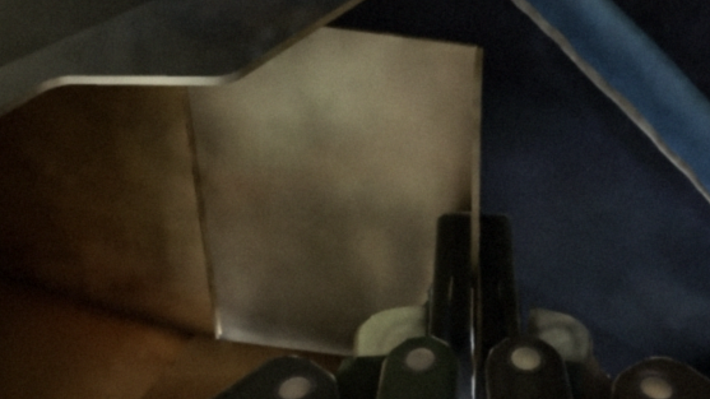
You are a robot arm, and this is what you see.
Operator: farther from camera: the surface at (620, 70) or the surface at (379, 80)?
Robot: the surface at (620, 70)
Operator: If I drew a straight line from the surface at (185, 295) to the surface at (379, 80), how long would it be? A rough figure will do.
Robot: approximately 0.08 m
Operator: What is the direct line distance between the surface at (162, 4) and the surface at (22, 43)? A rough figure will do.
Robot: approximately 0.03 m
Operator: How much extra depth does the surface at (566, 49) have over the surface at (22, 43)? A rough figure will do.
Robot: approximately 0.04 m
